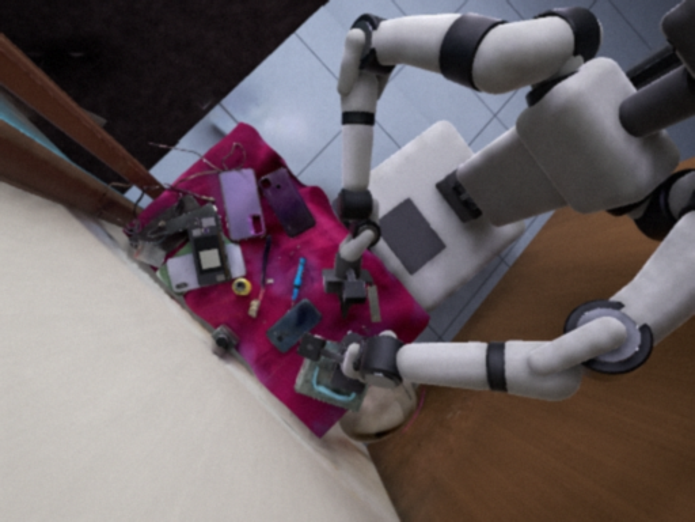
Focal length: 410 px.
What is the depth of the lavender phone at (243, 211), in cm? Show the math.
Real size ≈ 16.2 cm
Edge pixels: (236, 170), (248, 239)
Apparent size = sqrt((248 - 236)^2 + (239 - 170)^2) = 70 px
Depth = focal length * real size / apparent size = 410 * 16.2 / 70 = 94.9 cm
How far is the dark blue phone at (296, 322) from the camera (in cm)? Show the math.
Real size ≈ 12.3 cm
Edge pixels: (273, 343), (314, 307)
Apparent size = sqrt((314 - 273)^2 + (343 - 307)^2) = 55 px
Depth = focal length * real size / apparent size = 410 * 12.3 / 55 = 91.7 cm
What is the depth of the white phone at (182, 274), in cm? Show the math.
Real size ≈ 7.6 cm
Edge pixels: (178, 257), (187, 290)
Apparent size = sqrt((187 - 178)^2 + (290 - 257)^2) = 34 px
Depth = focal length * real size / apparent size = 410 * 7.6 / 34 = 91.6 cm
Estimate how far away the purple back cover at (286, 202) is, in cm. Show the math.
Real size ≈ 15.6 cm
Edge pixels: (270, 174), (303, 232)
Apparent size = sqrt((303 - 270)^2 + (232 - 174)^2) = 67 px
Depth = focal length * real size / apparent size = 410 * 15.6 / 67 = 95.5 cm
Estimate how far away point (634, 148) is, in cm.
54.3
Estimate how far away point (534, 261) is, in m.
1.380
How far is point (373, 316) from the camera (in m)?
0.965
